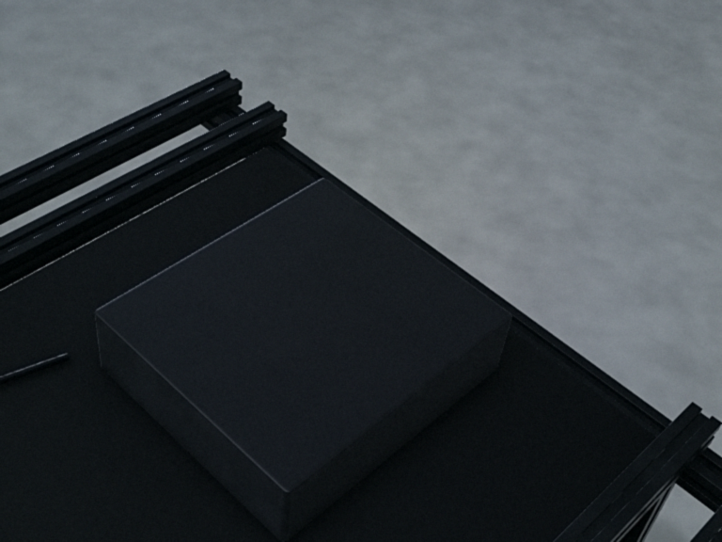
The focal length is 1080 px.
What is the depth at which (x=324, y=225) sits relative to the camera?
960mm

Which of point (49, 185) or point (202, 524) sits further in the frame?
point (49, 185)

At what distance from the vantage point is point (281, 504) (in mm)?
779

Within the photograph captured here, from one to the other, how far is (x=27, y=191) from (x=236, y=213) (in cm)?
19.9

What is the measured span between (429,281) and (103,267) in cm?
30.4

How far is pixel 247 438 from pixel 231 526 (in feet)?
0.255

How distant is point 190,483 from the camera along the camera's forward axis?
0.843 m

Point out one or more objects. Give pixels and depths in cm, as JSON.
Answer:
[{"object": "black wire", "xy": [34, 368], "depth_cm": 89.8}, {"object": "black box", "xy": [263, 333], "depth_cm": 86.5}]

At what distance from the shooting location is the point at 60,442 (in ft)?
2.813

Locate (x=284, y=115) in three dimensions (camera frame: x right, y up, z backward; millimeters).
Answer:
(-81, 164, -1139)

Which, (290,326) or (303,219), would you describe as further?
(303,219)

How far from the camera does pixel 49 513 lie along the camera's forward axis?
813 mm

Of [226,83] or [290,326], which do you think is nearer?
[290,326]

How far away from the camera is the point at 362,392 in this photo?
0.832 metres

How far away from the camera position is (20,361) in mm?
910

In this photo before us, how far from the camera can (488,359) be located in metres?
0.920

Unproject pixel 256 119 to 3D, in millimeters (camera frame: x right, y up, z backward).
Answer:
(-111, 159, -1137)

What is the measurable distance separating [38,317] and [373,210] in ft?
1.137
